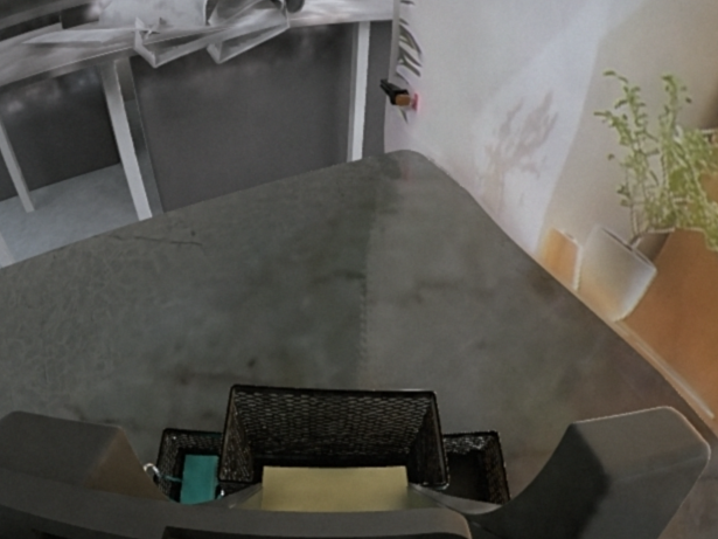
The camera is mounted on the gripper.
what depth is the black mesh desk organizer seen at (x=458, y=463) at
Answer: 28.1 cm
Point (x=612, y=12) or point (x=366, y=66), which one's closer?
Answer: point (x=612, y=12)
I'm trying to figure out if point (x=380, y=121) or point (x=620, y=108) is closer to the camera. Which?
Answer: point (x=620, y=108)
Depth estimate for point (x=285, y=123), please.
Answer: 154.0 cm
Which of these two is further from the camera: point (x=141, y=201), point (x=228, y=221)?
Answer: point (x=141, y=201)
